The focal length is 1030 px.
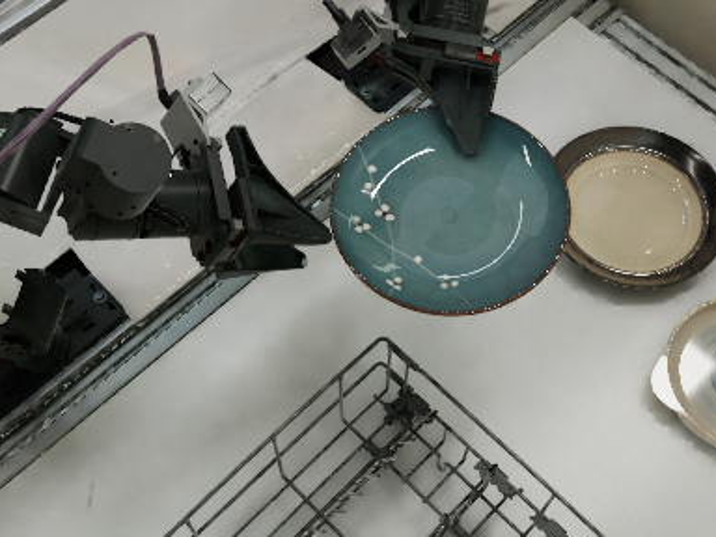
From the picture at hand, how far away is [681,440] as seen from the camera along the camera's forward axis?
3.729 ft

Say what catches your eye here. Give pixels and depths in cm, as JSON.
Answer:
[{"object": "teal plate", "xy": [461, 261], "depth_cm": 90.7}, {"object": "grey wire dish rack", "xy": [409, 401], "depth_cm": 107.3}, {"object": "dark-rimmed cream plate", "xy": [627, 194], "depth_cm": 127.3}]

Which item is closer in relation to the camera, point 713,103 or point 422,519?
point 422,519

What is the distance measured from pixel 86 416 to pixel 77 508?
0.108 metres

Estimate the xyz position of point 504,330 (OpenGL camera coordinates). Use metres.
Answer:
(0.171, -0.073, -1.200)

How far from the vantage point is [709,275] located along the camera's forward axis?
4.033 ft

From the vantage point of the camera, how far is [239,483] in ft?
3.679

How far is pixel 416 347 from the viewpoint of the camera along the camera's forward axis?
119.1cm

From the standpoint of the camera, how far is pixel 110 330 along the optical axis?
3.968 ft

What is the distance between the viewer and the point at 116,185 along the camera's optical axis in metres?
0.732

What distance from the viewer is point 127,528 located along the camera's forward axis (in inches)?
43.33

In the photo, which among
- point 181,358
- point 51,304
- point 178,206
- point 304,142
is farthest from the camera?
point 304,142

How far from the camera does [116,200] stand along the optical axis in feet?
2.464

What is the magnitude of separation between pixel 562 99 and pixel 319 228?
1.945 ft

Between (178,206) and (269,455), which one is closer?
(178,206)

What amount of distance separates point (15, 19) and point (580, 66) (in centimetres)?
77.1

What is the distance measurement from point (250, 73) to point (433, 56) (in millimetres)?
479

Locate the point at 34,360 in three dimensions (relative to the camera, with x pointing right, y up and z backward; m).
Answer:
(-0.358, -0.102, -1.134)
